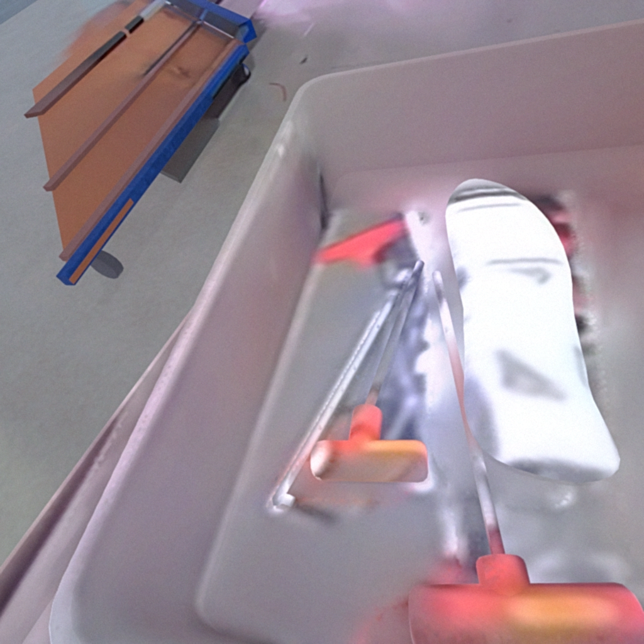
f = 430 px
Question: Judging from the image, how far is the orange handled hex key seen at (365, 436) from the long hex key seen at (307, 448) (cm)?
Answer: 3.6 cm.

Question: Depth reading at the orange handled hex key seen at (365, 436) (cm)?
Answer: 21.7 cm.

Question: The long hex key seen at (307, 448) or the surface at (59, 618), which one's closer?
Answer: The surface at (59, 618).

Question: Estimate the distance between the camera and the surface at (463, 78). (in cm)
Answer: 30.7 cm.

